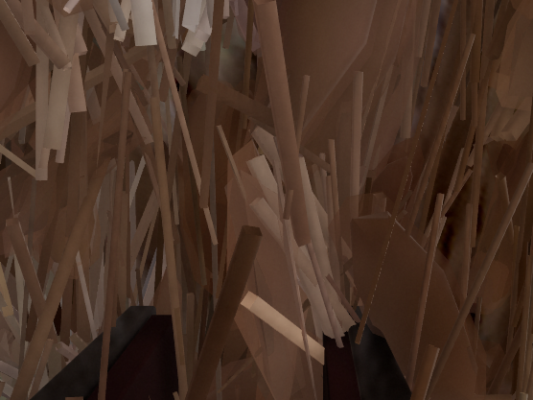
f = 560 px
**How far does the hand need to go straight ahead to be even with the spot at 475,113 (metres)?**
I'd say 0.013 m.

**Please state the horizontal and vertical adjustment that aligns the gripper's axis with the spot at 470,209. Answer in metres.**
Go 0.035 m to the right and 0.022 m up.

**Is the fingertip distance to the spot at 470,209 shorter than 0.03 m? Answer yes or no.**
no

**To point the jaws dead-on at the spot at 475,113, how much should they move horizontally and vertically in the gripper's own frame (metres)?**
To center the spot at 475,113 on the tool axis, the gripper moves 0.033 m to the right and 0.038 m up.

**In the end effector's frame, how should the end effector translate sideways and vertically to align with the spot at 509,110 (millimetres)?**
The sideways and vertical offset from the gripper's axis to the spot at 509,110 is 41 mm to the right and 38 mm up.

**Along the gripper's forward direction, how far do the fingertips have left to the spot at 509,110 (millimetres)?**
The spot at 509,110 is 22 mm ahead.

